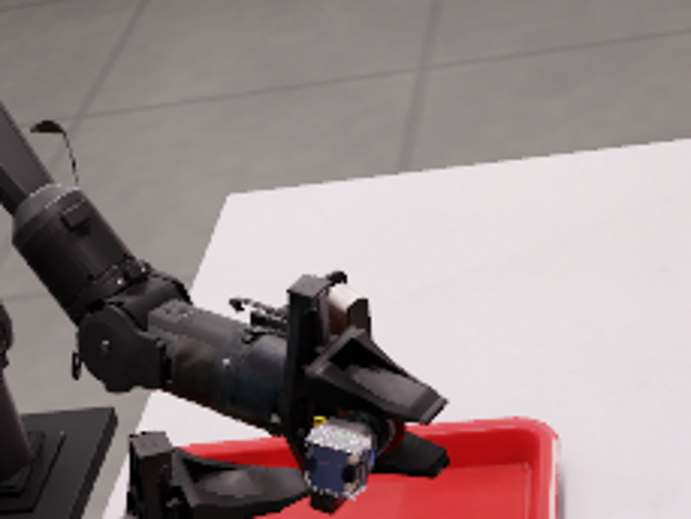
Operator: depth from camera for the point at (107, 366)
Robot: approx. 1.079 meters
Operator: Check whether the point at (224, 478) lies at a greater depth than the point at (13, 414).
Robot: no
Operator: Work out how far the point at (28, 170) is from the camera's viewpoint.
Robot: approx. 1.100 meters
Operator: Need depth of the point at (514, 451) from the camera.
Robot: approx. 1.286 meters
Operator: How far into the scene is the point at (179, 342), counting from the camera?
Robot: approx. 1.051 meters
